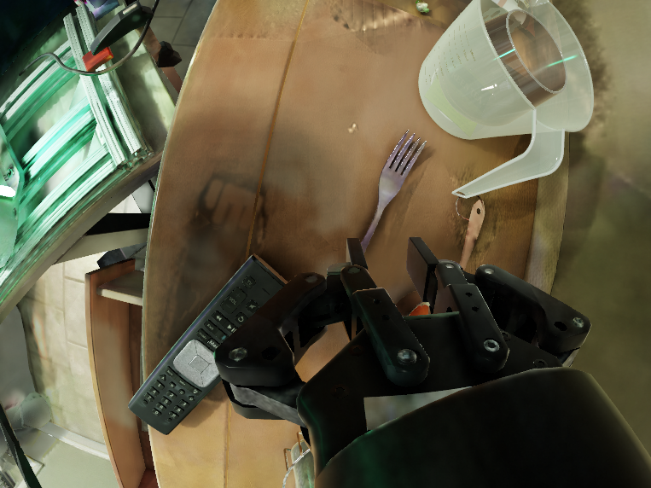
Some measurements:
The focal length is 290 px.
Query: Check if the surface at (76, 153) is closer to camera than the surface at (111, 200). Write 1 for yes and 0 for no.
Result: 1
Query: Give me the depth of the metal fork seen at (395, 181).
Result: 9.7 inches
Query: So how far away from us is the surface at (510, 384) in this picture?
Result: 1.4 inches
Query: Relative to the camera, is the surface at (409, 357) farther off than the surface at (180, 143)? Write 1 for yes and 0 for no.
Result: 0
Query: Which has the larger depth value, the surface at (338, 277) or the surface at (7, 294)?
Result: The surface at (7, 294)
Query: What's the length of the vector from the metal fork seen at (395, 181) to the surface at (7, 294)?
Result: 22.3 inches
